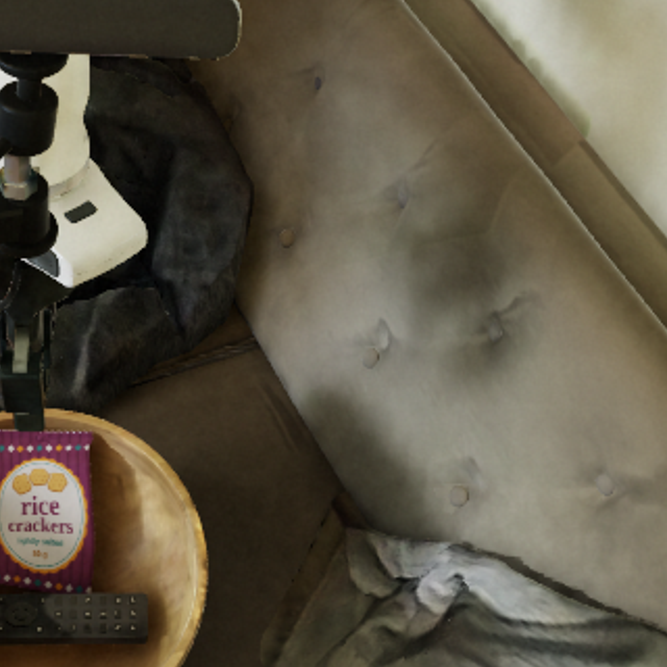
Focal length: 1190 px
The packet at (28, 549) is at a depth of 98.1 centimeters.
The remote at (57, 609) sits 95.9 centimeters from the camera.
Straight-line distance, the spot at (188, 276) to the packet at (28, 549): 32.8 centimeters.
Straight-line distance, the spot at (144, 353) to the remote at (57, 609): 30.1 centimeters.
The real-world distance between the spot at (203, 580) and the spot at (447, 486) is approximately 26.9 centimeters.
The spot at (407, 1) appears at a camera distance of 118.3 centimeters.
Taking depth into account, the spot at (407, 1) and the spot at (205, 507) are 53.0 centimeters apart.
